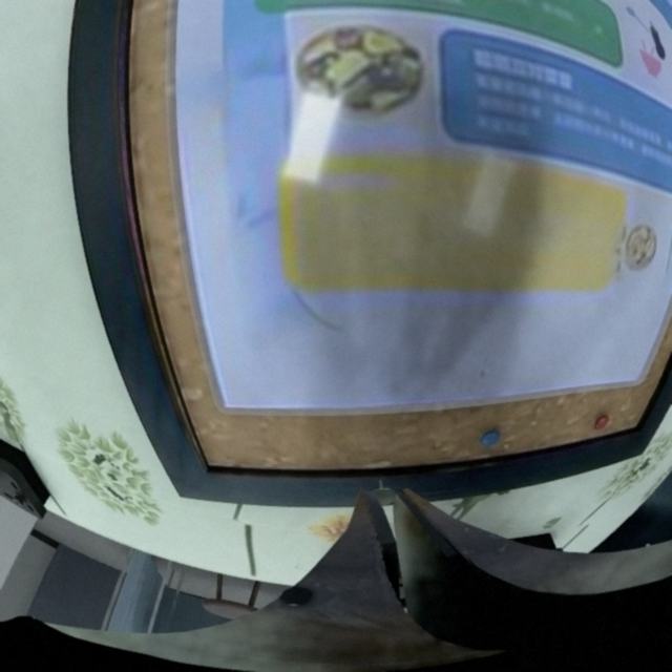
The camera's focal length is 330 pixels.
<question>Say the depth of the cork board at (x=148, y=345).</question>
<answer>Close to 10.9 centimetres.</answer>
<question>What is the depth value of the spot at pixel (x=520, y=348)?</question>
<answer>It's 11.2 centimetres away.</answer>
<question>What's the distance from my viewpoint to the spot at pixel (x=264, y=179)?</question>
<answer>Roughly 8.7 centimetres.</answer>
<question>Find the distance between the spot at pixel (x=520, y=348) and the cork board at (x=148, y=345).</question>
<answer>approx 13.9 centimetres</answer>
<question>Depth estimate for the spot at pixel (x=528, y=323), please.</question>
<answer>Looks like 10.7 centimetres.</answer>
